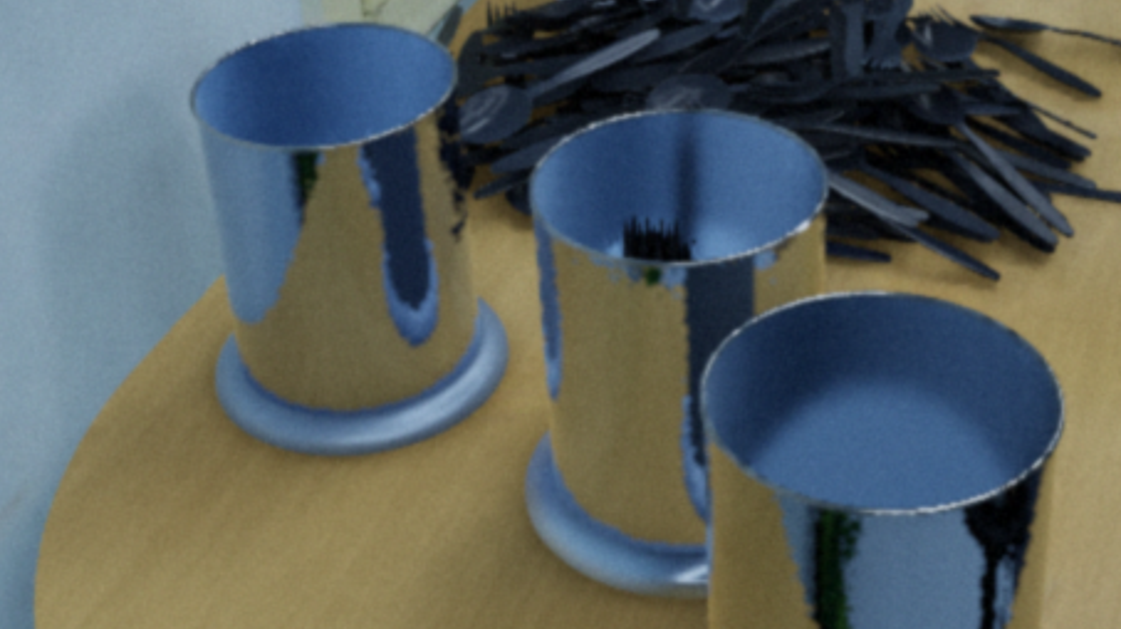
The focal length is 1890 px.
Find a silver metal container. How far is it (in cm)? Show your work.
Pixel: (325, 367)
Edges: (331, 22), (370, 452)
Span in the image = √((370 - 331)² + (452 - 22)²) = 432 px
Real span ≈ 21.9 cm
Distance = focal length · real span / span in the image = 1890 · 21.9 / 432 = 95.8 cm
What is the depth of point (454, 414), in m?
0.940
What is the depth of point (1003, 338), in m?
0.706
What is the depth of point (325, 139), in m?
0.996
